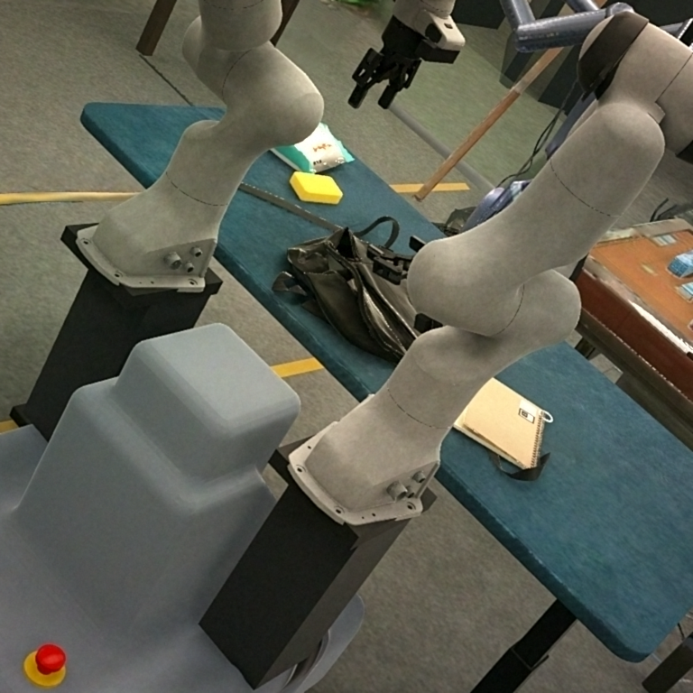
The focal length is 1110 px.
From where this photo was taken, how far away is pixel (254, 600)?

1.70 meters.

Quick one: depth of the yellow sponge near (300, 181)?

2.27 meters.

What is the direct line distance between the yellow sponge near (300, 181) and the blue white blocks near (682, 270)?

1.35 meters.

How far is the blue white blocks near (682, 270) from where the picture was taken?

3.13 meters.

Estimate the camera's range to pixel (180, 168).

1.67 meters.

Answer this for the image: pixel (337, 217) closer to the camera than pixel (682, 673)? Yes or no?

Yes.

